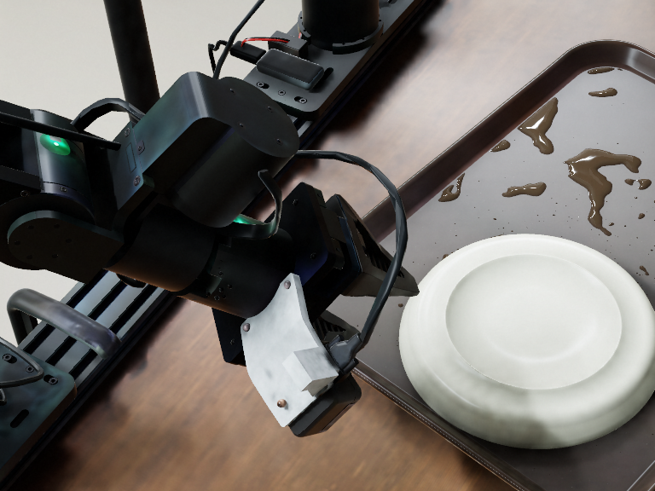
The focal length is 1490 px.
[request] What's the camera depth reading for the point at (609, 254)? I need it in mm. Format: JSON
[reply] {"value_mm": 1100}
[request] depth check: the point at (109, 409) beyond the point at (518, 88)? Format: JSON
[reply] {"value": false}
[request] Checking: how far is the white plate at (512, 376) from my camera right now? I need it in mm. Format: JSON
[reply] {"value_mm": 1000}
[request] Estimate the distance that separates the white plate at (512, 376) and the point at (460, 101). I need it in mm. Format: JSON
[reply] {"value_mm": 302}
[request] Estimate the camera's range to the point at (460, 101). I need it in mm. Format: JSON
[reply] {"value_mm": 1222}
